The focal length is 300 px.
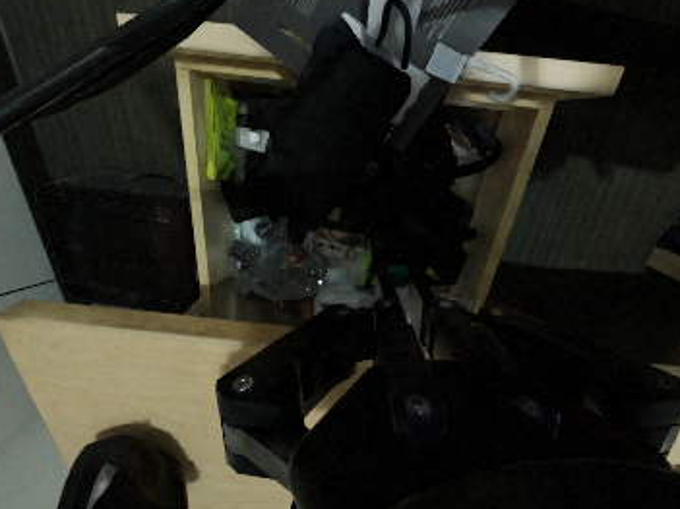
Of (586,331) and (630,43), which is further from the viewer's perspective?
(586,331)

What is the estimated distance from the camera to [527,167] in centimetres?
27.3

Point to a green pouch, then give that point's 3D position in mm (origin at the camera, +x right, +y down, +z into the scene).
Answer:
[219, 146], at (-122, -112, 316)

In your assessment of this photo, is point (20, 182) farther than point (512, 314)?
Yes

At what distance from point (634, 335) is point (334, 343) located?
141.2 cm

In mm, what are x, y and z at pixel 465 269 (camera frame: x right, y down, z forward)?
(159, 19, 374)

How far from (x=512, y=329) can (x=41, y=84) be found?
6.03 inches

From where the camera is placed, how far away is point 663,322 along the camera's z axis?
100.7 centimetres

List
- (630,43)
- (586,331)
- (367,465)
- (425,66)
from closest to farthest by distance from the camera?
(367,465) < (425,66) < (630,43) < (586,331)

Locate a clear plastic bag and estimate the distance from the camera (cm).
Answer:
[279,277], 38.8 cm

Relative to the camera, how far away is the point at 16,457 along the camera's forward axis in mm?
910

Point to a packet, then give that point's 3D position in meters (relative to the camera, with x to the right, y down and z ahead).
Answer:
[332,246], at (-0.008, -0.010, 0.403)

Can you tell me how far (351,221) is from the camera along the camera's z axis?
0.396m

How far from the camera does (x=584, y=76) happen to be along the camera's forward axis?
0.218 metres

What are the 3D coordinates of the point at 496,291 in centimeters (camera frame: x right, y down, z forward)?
(54.2, 12.5, 102.4)

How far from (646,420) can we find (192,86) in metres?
0.354

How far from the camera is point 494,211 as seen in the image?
0.313 meters

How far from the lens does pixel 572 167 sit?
84.2cm

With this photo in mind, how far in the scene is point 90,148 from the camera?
968 mm
